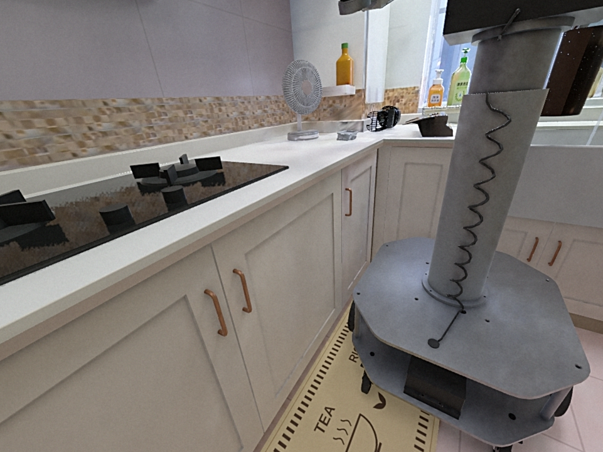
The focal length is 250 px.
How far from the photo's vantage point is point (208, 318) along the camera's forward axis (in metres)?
0.445

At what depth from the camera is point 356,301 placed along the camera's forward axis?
0.783m

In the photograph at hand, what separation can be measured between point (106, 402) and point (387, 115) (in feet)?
4.642

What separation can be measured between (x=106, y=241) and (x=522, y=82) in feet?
2.611

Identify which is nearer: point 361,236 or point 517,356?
point 517,356

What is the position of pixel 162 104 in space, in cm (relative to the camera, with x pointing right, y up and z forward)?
(-47.6, 41.7, 86.2)

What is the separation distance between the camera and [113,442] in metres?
0.349

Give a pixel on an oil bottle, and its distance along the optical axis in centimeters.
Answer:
[346, 66], 119.7 centimeters

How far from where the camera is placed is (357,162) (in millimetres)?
918

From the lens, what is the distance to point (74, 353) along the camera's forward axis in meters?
0.288

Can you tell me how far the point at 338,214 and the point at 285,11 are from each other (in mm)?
1151

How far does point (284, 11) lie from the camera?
1.265 meters

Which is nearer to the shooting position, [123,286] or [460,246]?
[123,286]

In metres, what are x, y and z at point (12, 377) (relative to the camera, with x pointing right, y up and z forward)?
(-0.285, -0.150, 0.248)

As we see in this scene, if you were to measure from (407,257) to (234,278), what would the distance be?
0.743 meters

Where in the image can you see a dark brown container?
(574, 86)

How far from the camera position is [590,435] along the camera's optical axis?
70.0cm

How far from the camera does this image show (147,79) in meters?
0.813

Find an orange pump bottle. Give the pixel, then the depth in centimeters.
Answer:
(435, 101), 130.9 centimeters
